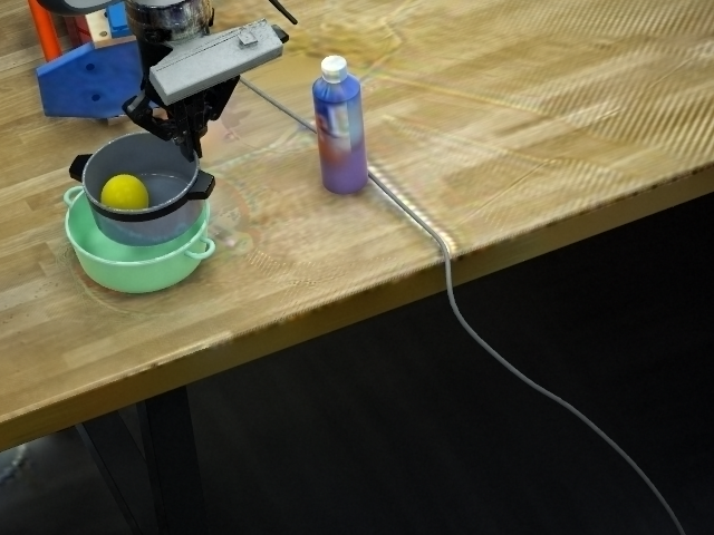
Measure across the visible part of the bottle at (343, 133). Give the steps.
Real size ~ 5.2 cm
Edges: (316, 136), (364, 131)
Size in the image = sqrt((364 - 316)**2 + (136 - 131)**2) = 48 px
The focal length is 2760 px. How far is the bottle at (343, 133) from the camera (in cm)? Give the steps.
Distance = focal length * real size / size in the image = 2760 * 5.2 / 48 = 299.0 cm
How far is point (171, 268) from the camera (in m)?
2.885
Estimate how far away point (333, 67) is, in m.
2.905
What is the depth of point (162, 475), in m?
3.176
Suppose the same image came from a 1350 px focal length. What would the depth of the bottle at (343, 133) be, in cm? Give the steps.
Distance = focal length * real size / size in the image = 1350 * 5.2 / 48 = 146.2 cm
